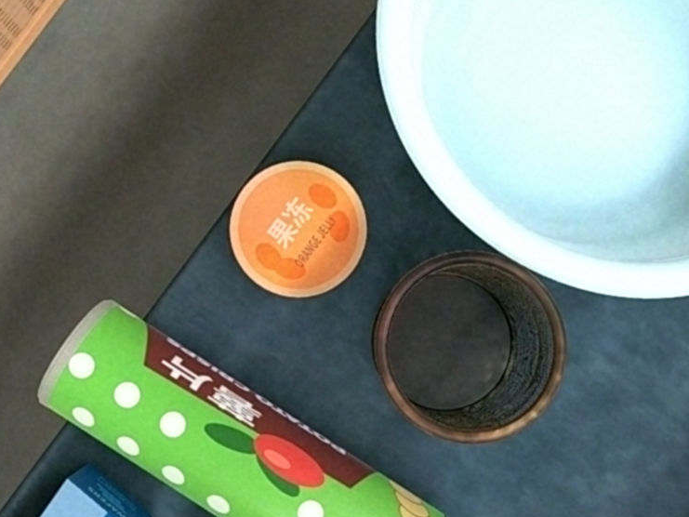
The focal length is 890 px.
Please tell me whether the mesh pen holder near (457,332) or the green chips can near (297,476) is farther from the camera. mesh pen holder
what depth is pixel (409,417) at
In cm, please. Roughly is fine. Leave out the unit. 44
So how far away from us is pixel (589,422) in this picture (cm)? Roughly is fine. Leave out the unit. 55
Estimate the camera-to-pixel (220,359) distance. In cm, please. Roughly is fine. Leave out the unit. 54
